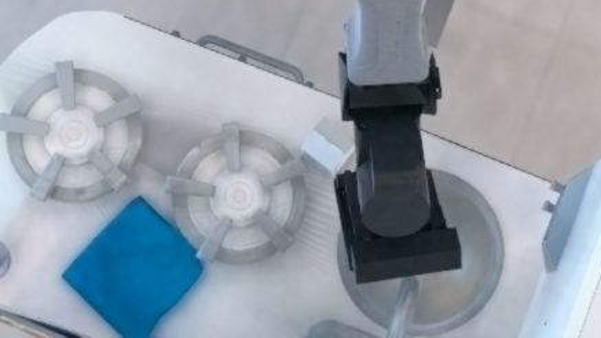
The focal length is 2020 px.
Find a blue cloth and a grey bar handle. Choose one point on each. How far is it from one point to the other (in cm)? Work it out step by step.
Blue cloth: at (120, 263), depth ≈ 192.7 cm
Grey bar handle: at (224, 46), depth ≈ 211.3 cm
Offset in the image plane ≈ 21.9 cm
Depth offset = 211.3 - 192.7 = 18.6 cm
Straight-line distance = sqrt(offset in the image plane^2 + depth offset^2) = sqrt(21.9^2 + 18.6^2) = 28.7 cm
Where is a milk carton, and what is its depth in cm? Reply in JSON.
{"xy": [325, 143], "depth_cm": 188.7}
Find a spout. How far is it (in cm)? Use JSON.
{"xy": [406, 307], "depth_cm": 178.6}
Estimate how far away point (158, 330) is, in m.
1.926
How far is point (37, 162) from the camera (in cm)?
194.4
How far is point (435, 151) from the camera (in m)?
1.973
